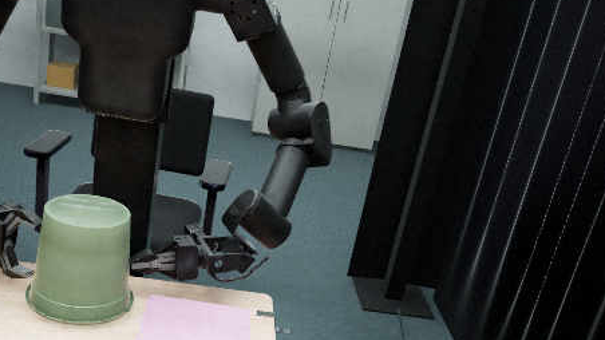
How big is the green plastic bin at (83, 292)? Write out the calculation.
Physical span ≈ 27.0 cm
Opposite edges: (79, 194), (79, 324)
Span in the image = 324 - 194 = 130 px
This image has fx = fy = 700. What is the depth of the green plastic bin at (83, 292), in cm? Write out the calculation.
Depth = focal length · physical span / span in the image = 700 · 27.0 / 130 = 145.4 cm
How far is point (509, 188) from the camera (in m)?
2.515
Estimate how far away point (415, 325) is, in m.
2.923
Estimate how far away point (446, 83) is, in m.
2.696
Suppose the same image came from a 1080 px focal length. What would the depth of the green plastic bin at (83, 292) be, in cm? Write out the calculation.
Depth = focal length · physical span / span in the image = 1080 · 27.0 / 130 = 224.3 cm
